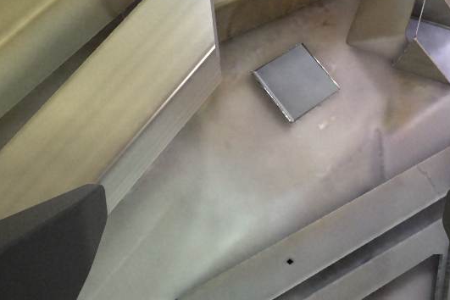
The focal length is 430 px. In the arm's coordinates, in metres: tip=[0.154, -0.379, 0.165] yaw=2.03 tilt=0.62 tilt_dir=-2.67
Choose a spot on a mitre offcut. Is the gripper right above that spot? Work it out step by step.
Mitre offcut: pixel (388, 14)
Spot straight below the gripper: (261, 233)
Offset right in the image ≈ 0.087 m
Offset up in the image ≈ 0.148 m
Image right, in the arm's axes = (cos(yaw), sin(yaw)) = (cos(2.03), sin(2.03)) = (-0.443, 0.896)
Image up, in the arm's axes = (-sin(yaw), cos(yaw)) = (-0.896, -0.443)
Move = offset right * image right + offset up * image up = 0.087 * (-0.443, 0.896) + 0.148 * (-0.896, -0.443) = (-0.171, 0.012) m
Target = tip + move = (0.154, -0.379) + (-0.171, 0.012) = (-0.017, -0.367) m
Distance to move = sqrt((-0.171)^2 + 0.012^2) = 0.171 m
Lined up (within 0.02 m)? 0.171 >= 0.02, so no
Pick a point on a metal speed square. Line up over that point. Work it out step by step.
Metal speed square: pixel (258, 276)
Spot straight below the gripper: (261, 233)
Offset right in the image ≈ -0.002 m
Offset up in the image ≈ -0.026 m
Image right, in the arm's axes = (cos(yaw), sin(yaw)) = (cos(2.03), sin(2.03)) = (-0.443, 0.896)
Image up, in the arm's axes = (-sin(yaw), cos(yaw)) = (-0.896, -0.443)
Move = offset right * image right + offset up * image up = -0.002 * (-0.443, 0.896) + (-0.026) * (-0.896, -0.443) = (0.024, 0.010) m
Target = tip + move = (0.154, -0.379) + (0.024, 0.010) = (0.178, -0.369) m
Distance to move = sqrt(0.024^2 + 0.010^2) = 0.026 m
Lined up already (within 0.02 m)? 0.026 >= 0.02, so no
